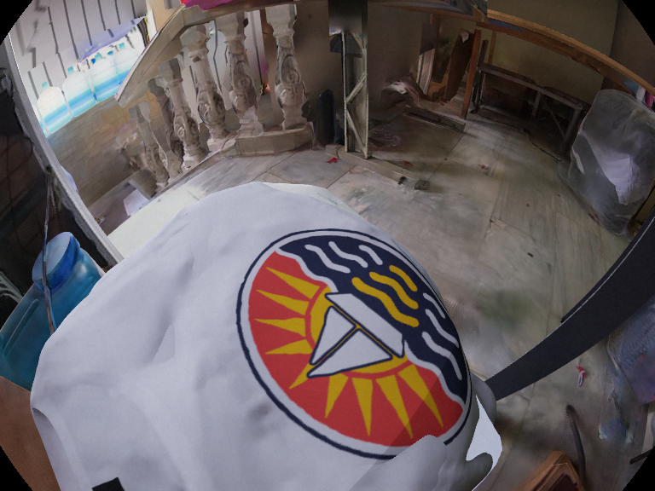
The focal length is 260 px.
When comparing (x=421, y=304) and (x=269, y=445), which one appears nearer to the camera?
(x=269, y=445)

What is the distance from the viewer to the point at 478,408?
0.420 ft

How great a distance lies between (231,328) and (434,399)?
12.5 centimetres

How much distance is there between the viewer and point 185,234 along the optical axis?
21.6 cm

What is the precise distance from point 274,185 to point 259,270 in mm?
114

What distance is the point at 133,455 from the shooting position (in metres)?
0.088

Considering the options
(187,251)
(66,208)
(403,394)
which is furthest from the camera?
(66,208)

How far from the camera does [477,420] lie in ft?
0.397

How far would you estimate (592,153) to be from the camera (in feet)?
2.513

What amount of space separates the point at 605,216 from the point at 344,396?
4.939ft

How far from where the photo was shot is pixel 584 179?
85.0 centimetres

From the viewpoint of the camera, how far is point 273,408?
4.71 inches

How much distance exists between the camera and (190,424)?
0.105 meters

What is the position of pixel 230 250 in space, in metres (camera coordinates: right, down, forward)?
(-0.076, 0.004, 0.199)

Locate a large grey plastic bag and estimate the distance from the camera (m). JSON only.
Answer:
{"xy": [616, 176], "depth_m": 0.646}

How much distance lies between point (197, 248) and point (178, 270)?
0.086ft

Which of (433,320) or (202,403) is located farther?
(433,320)

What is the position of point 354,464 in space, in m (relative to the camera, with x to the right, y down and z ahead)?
(0.013, 0.107, 0.098)
